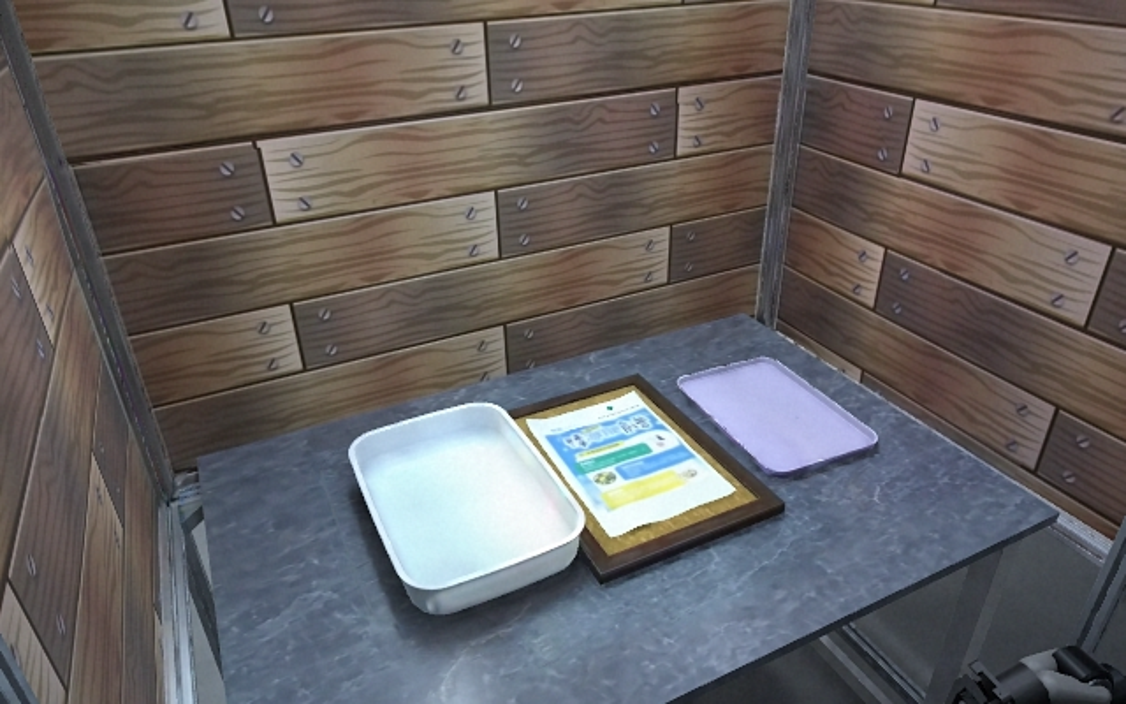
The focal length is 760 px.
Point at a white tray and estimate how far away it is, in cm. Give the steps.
Position in the image: (504, 504)
Endpoints: (380, 535), (550, 467)
Size in the image = √((550 − 380)² + (535 − 467)²) = 183 px
Physical size ≈ 25.1 cm
Distance from the camera = focal length × physical size ÷ size in the image = 760 × 25.1 ÷ 183 = 104.2 cm
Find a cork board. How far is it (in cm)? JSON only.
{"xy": [695, 521], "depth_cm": 106.1}
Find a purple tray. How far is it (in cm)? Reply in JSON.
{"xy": [782, 440], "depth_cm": 123.7}
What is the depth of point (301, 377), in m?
1.26
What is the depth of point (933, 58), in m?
1.16
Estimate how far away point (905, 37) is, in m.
1.20
